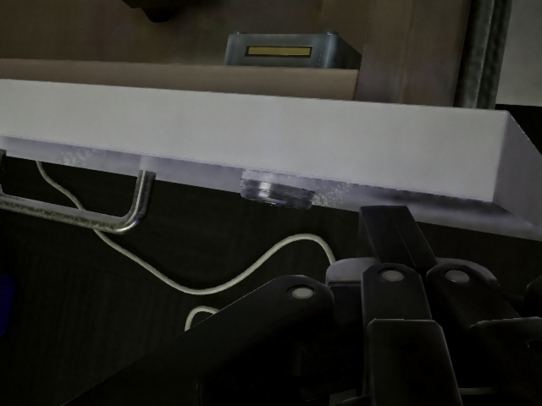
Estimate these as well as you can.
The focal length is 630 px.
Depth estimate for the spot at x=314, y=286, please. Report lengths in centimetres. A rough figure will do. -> 12 cm
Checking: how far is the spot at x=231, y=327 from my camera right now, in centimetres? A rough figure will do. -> 11 cm
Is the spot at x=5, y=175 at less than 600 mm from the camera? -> No
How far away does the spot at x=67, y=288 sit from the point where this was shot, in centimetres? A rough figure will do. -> 132 cm
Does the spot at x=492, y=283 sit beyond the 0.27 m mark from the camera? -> No
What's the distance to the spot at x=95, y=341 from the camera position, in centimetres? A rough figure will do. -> 127 cm
